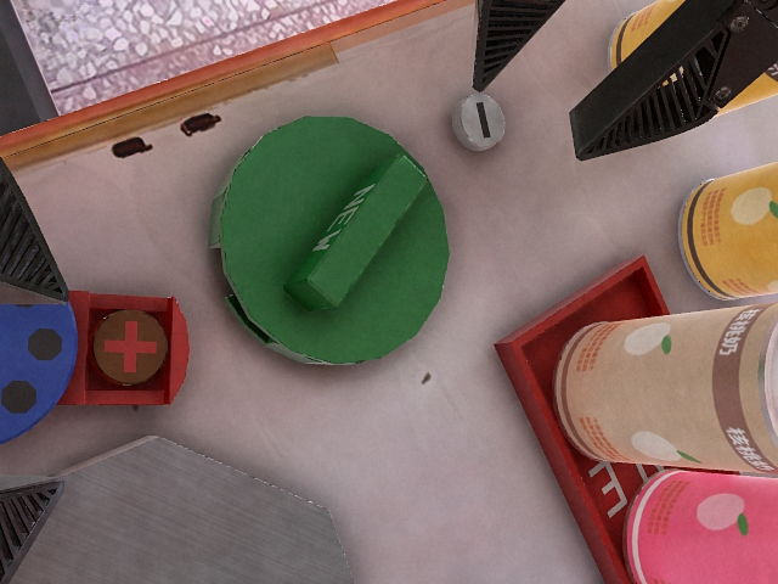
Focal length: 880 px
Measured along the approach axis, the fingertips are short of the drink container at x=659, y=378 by 140 mm.
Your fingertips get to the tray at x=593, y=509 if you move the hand 156 mm to the right, 46 mm down and 192 mm forward.
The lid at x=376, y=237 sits 301 mm from the camera.
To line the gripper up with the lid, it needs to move 72 mm to the right.
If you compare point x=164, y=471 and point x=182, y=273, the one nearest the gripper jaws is point x=164, y=471.
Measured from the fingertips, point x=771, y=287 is 333 mm away.
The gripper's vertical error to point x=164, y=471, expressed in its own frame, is 24 mm down.
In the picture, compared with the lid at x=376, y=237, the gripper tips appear lower.
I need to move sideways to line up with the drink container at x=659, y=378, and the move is 173 mm to the right.
